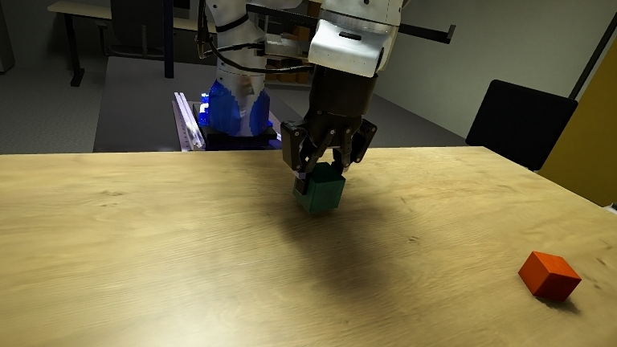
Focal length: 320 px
Prompt: By how much does the camera's distance to the surface at [600, 277] exceed its distance to the surface at [60, 263], in cm?
Response: 14.4 cm

Prompt: Which is more close to camera, the surface at [300, 213] or the office chair at [504, 125]?
Response: The surface at [300, 213]

Prompt: Does the camera see the surface at [602, 282] at a greater distance than the surface at [16, 326]? (yes/no)
Response: Yes

Prompt: Could you figure out which of the surface at [79, 308] and the surface at [455, 339] is farther away?
Response: The surface at [455, 339]

Prompt: Between the surface at [300, 213] and the office chair at [504, 125], what's the distance, in cm?
Response: 187.8 cm

Prompt: how far is the surface at [60, 263] from the surface at [455, 339] in real life
Answer in cm.
Response: 39.0 cm

Prompt: What's the as-the-crow-flies distance from the surface at [16, 326] to the surface at [602, 282], in cm?
Response: 66.3 cm

